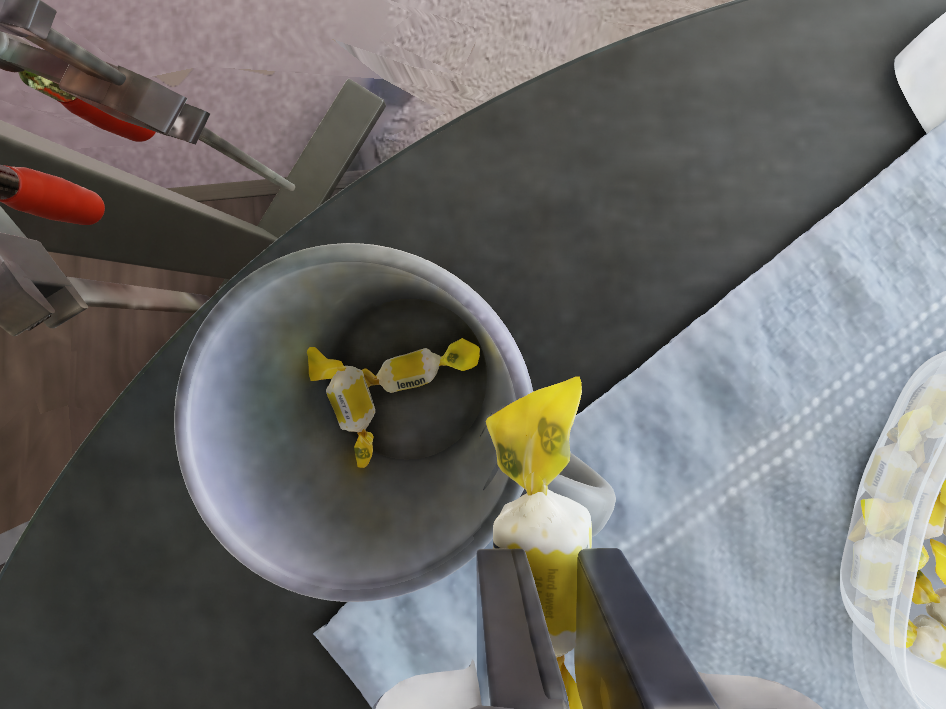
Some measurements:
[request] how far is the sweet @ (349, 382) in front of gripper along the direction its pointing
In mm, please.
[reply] about 128 millimeters
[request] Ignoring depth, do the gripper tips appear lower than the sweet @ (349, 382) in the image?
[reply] yes
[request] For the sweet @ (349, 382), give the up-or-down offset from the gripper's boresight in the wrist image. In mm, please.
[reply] up by 17 millimeters
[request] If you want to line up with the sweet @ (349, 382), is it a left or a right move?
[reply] left
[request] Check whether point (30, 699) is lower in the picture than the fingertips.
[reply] yes
